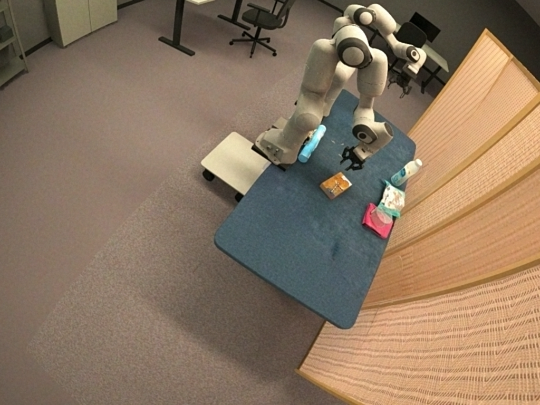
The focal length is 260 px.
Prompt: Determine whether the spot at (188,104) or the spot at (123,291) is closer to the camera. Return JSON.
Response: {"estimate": "spot at (123,291)"}

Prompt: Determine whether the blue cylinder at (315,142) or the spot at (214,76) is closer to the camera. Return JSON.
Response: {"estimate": "blue cylinder at (315,142)"}

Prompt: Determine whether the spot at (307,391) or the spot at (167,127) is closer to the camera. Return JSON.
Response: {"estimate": "spot at (307,391)"}

